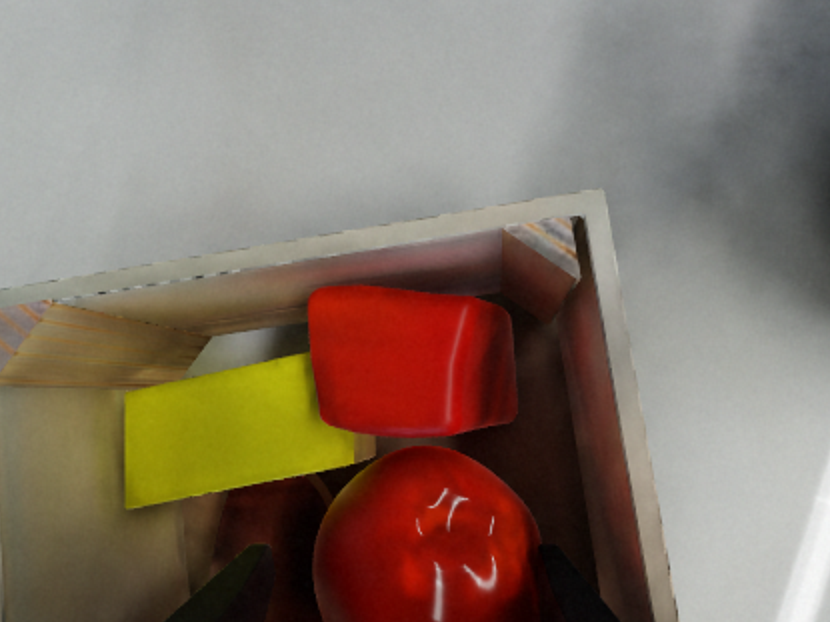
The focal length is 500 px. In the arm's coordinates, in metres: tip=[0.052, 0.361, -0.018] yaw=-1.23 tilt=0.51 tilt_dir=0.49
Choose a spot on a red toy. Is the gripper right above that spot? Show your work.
Red toy: at (443, 373)
Where the gripper would land: (426, 521)
Error right in the picture ≈ 0.009 m
Error up in the picture ≈ 0.043 m
Picture right, in the arm's axes = (cos(yaw), sin(yaw)) = (cos(-1.23), sin(-1.23)) = (0.334, -0.942)
Picture up, in the arm's axes = (-sin(yaw), cos(yaw)) = (0.942, 0.334)
Move = error right × picture right + error up × picture up = 0.009 × (0.334, -0.942) + 0.043 × (0.942, 0.334) = (0.044, 0.006) m
Target = tip + move = (0.052, 0.361) + (0.044, 0.006) = (0.096, 0.367) m
Length of the move = √(0.044² + 0.006²) = 0.044 m
Lined up (within 0.02 m)? 0.044 ≥ 0.02, so no
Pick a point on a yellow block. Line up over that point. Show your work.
Yellow block: at (261, 441)
Where the gripper would land: (426, 521)
Error right in the picture ≈ -0.038 m
Error up in the picture ≈ 0.026 m
Picture right, in the arm's axes = (cos(yaw), sin(yaw)) = (cos(-1.23), sin(-1.23)) = (0.334, -0.942)
Picture up, in the arm's axes = (-sin(yaw), cos(yaw)) = (0.942, 0.334)
Move = error right × picture right + error up × picture up = -0.038 × (0.334, -0.942) + 0.026 × (0.942, 0.334) = (0.012, 0.044) m
Target = tip + move = (0.052, 0.361) + (0.012, 0.044) = (0.064, 0.405) m
Length of the move = √(0.012² + 0.044²) = 0.046 m
Lined up before the move (within 0.02 m)? 0.046 ≥ 0.02, so no
